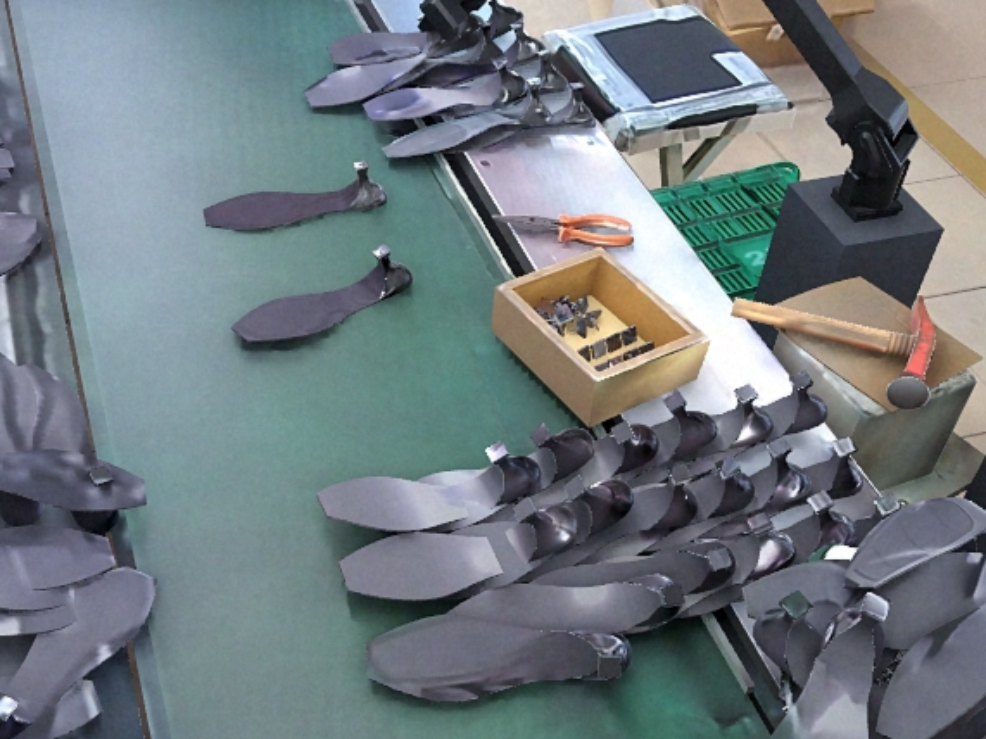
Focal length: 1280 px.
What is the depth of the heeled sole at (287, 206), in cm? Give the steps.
Actual span ≈ 20.7 cm
Endpoints: (216, 227), (374, 182)
Apparent span = √((374 − 216)² + (227 − 182)²) = 164 px
Depth = focal length × actual span / apparent span = 1280 × 20.7 / 164 = 161.6 cm
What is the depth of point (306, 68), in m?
1.867
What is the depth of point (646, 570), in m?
1.169
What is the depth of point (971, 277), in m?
2.867
